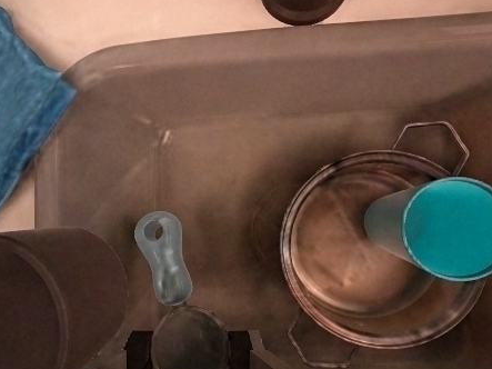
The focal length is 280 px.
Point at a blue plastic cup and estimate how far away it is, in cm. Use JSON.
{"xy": [459, 210], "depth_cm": 13.5}
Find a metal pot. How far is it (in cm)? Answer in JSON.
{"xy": [350, 280], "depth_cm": 17.0}
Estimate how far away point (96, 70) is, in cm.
12.4
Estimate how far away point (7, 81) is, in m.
0.12
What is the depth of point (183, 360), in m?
0.14
